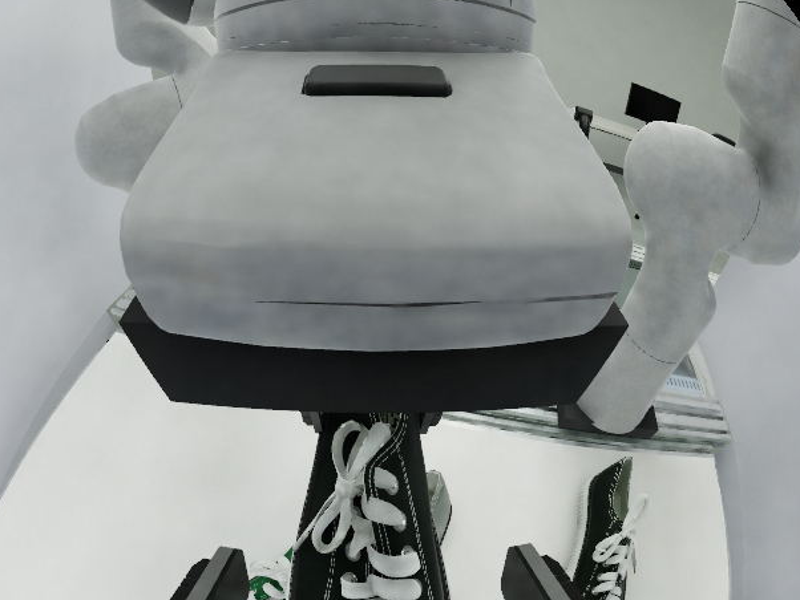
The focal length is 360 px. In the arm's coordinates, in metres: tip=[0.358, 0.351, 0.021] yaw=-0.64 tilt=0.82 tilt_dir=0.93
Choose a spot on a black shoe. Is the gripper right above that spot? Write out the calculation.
Black shoe: at (603, 587)
Spot straight below the gripper: (373, 576)
Error right in the picture ≈ 0.236 m
Error up in the picture ≈ -0.037 m
Picture right, in the arm's axes = (cos(yaw), sin(yaw)) = (cos(-0.64), sin(-0.64)) = (0.802, -0.597)
Picture up, in the arm's axes = (-sin(yaw), cos(yaw)) = (0.597, 0.802)
Move = error right × picture right + error up × picture up = 0.236 × (0.802, -0.597) + (-0.037) × (0.597, 0.802) = (0.167, -0.171) m
New position = tip + move = (0.358, 0.351) + (0.167, -0.171) = (0.525, 0.180) m
Length of the move = √(0.167² + (-0.171)²) = 0.239 m
Lined up (within 0.02 m)? 0.239 ≥ 0.02, so no
